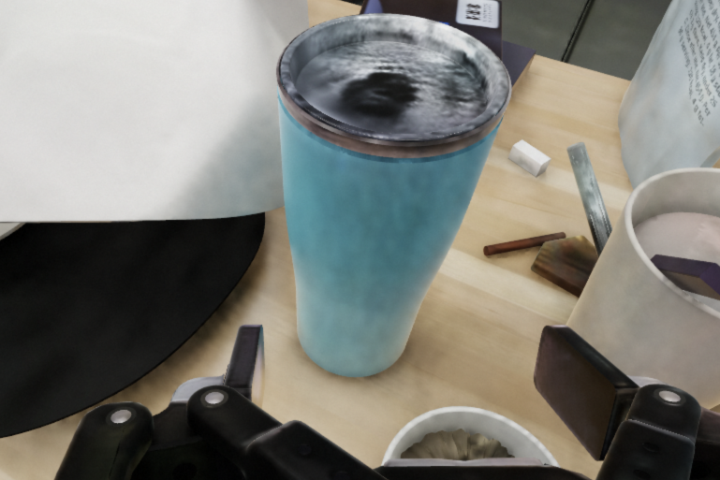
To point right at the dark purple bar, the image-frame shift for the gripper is up.
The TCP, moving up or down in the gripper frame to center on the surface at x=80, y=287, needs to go 2.6 centimetres down.
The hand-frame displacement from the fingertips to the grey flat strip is 14.1 centimetres to the right, 2.5 centimetres up and 15.7 centimetres forward.
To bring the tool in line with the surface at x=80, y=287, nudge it left.
